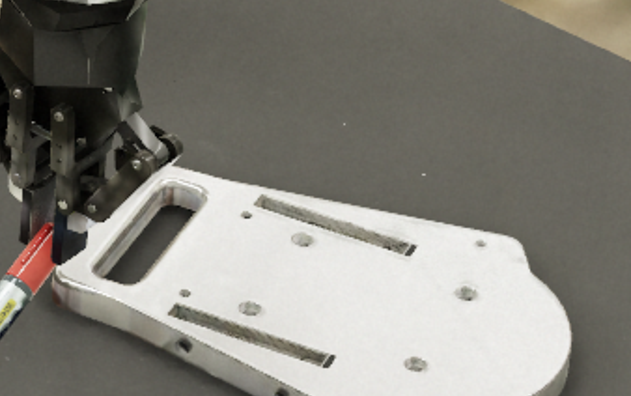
### Using depth, how far is point (596, 172) from the silver metal plate near (394, 331)? (in m)
About 0.22 m

### Please compute the straight-line distance between point (336, 178) and point (249, 40). (in m)
About 0.14 m

### Estimate the real-world distance between point (75, 297) and point (43, 324). (in m)
About 0.02 m

### Is the silver metal plate near (394, 331) more distant from the camera than 7 m? Return a boolean.
False

### For this image, determine the depth of point (249, 40). (in m)
About 3.12 m

### What is the true 3D distance from point (178, 307) to point (370, 342)? (in m)
About 0.11 m

### Please tell me the depth of point (178, 307) as seen from the camera. (in m)
About 2.89 m

